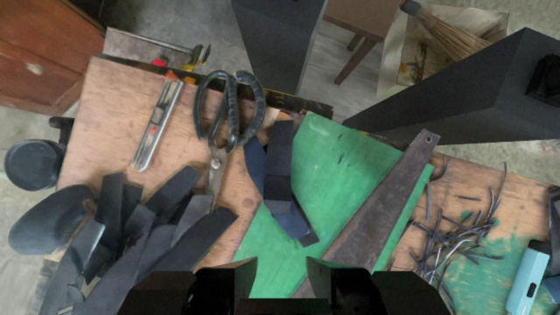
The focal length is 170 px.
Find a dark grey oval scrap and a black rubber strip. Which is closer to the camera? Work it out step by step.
Dark grey oval scrap: pixel (49, 226), depth ≈ 22.7 cm
Black rubber strip: pixel (276, 150), depth ≈ 26.3 cm
Compare the depths: 22.7 < 26.3
Closer: dark grey oval scrap
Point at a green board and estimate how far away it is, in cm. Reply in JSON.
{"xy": [335, 185], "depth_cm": 26.9}
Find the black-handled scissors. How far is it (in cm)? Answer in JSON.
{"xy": [216, 157], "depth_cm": 26.6}
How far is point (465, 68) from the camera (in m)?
0.358
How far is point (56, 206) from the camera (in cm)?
23.5
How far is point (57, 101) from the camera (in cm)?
93.7
